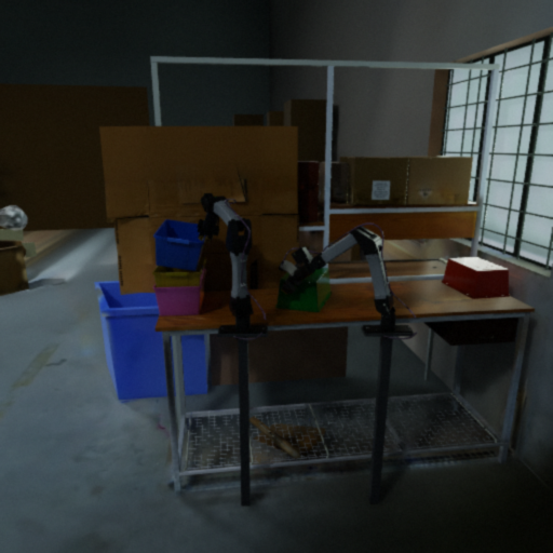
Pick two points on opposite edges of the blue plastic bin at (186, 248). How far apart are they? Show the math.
Actual span ~ 20.9 cm
Edge pixels: (155, 241), (202, 248)
Apparent span = sqrt((202 - 155)**2 + (248 - 241)**2) = 48 px
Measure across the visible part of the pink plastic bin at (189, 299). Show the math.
Actual span ~ 22.4 cm
Edge pixels: (157, 302), (203, 291)
Apparent span = sqrt((203 - 157)**2 + (302 - 291)**2) = 47 px
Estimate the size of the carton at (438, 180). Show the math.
Actual span ~ 36.7 cm
Edge pixels: (407, 180), (470, 180)
Apparent span = 470 - 407 = 63 px
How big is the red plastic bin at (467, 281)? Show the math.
Actual span ~ 33.8 cm
Edge pixels: (444, 278), (508, 278)
Apparent span = 508 - 444 = 64 px
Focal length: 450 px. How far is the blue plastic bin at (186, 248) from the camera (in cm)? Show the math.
Depth = focal length * actual span / apparent span = 450 * 20.9 / 48 = 195.9 cm
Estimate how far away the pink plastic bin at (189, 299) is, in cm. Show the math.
Depth = focal length * actual span / apparent span = 450 * 22.4 / 47 = 214.5 cm
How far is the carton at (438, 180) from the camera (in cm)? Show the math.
Depth = focal length * actual span / apparent span = 450 * 36.7 / 63 = 262.1 cm
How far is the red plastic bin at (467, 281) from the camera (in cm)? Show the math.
Depth = focal length * actual span / apparent span = 450 * 33.8 / 64 = 237.7 cm
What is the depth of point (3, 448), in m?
2.591
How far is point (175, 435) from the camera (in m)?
2.142
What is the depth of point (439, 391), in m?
3.182
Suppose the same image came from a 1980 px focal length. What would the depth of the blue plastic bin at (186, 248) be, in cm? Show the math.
Depth = focal length * actual span / apparent span = 1980 * 20.9 / 48 = 862.1 cm
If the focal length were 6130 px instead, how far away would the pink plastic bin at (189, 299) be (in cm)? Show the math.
Depth = focal length * actual span / apparent span = 6130 * 22.4 / 47 = 2921.5 cm
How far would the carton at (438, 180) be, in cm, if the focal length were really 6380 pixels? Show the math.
Depth = focal length * actual span / apparent span = 6380 * 36.7 / 63 = 3716.6 cm
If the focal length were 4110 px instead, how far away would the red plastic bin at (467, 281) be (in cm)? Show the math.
Depth = focal length * actual span / apparent span = 4110 * 33.8 / 64 = 2170.6 cm
